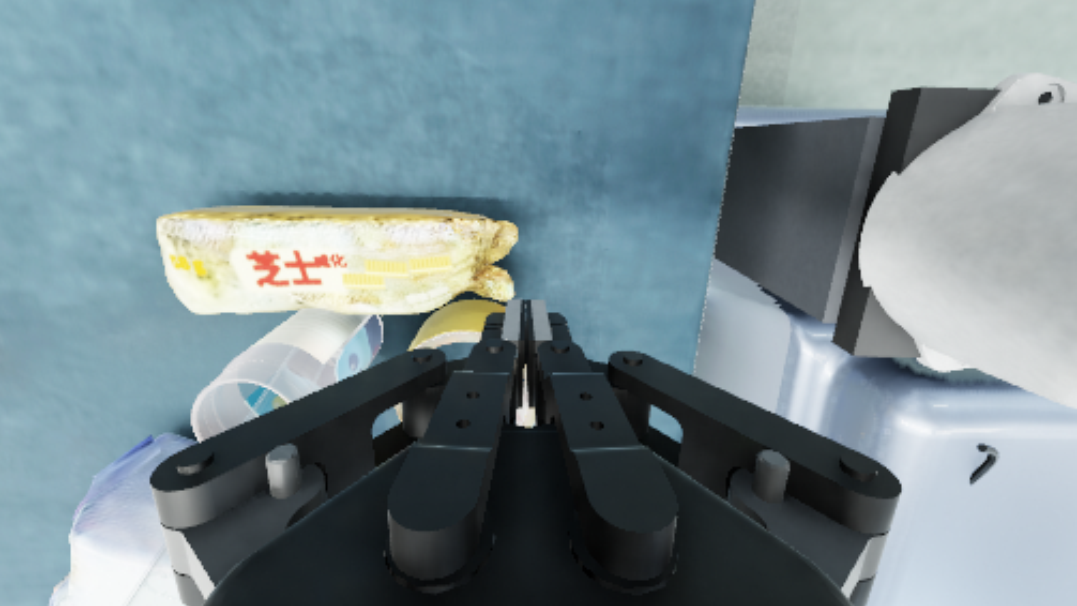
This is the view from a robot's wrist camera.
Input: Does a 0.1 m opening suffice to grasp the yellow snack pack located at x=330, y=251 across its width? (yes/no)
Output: yes
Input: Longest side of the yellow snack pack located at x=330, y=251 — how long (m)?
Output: 0.189 m
